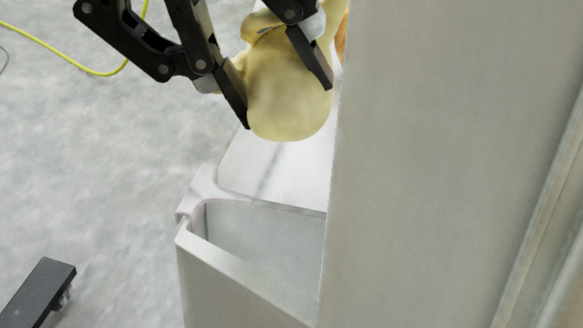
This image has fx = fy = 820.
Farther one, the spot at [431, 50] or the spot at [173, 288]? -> The spot at [173, 288].
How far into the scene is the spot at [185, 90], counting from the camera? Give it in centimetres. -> 199.5cm.
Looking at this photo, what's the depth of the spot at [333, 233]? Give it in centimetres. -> 32.7cm.
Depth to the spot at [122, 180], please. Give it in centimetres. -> 178.0cm.
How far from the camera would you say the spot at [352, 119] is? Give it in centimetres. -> 28.2cm.
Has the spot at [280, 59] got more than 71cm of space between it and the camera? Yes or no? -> No.
